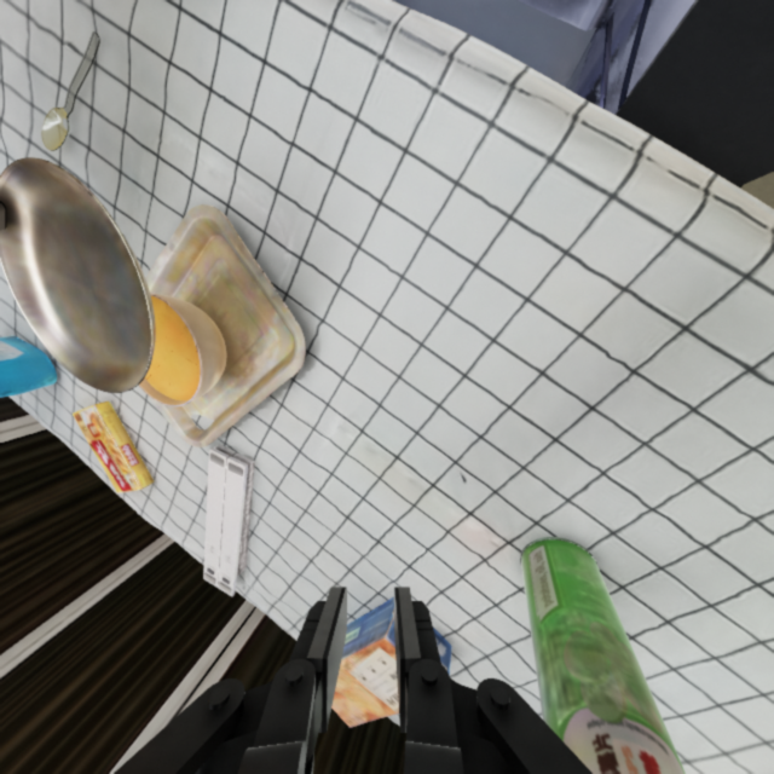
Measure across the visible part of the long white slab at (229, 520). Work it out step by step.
Real span: about 6.7 cm
Endpoints: (205, 518), (250, 522)
Span in the image = sqrt((250 - 205)^2 + (522 - 518)^2) = 45 px
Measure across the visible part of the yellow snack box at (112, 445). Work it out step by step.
Real span: about 14.6 cm
Endpoints: (90, 406), (137, 489)
Span in the image = sqrt((137 - 90)^2 + (489 - 406)^2) = 95 px
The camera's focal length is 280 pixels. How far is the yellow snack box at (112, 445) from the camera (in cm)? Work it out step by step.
Depth = focal length * real span / span in the image = 280 * 14.6 / 95 = 43.0 cm
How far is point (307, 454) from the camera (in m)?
0.331
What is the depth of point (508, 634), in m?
0.318
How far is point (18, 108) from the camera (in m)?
0.322
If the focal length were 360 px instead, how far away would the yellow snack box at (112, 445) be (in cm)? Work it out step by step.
Depth = focal length * real span / span in the image = 360 * 14.6 / 95 = 55.3 cm
